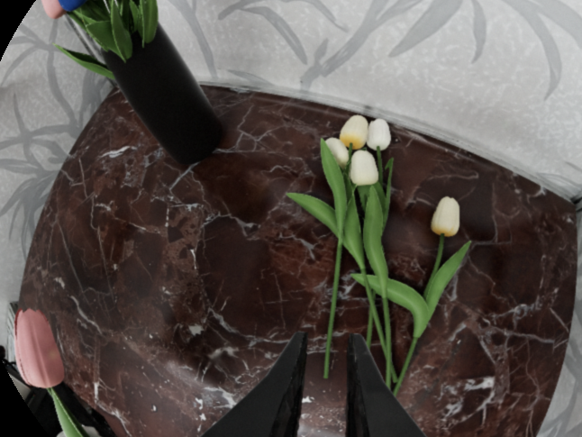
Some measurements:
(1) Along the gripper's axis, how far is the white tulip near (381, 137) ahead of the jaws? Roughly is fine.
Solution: 26 cm
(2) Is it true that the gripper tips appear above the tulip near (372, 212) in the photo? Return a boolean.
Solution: False
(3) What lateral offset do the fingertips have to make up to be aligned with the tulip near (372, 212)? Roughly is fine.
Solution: Right: 4 cm
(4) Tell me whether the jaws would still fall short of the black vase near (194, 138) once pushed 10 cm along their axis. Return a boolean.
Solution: True
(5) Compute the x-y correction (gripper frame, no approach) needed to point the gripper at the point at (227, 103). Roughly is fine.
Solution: Left: 19 cm, then up: 11 cm
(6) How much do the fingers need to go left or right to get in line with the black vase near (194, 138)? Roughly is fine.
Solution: Left: 19 cm
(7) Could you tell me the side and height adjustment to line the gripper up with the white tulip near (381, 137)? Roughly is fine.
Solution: Right: 6 cm, then up: 5 cm
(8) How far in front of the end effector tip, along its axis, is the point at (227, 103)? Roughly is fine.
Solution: 34 cm
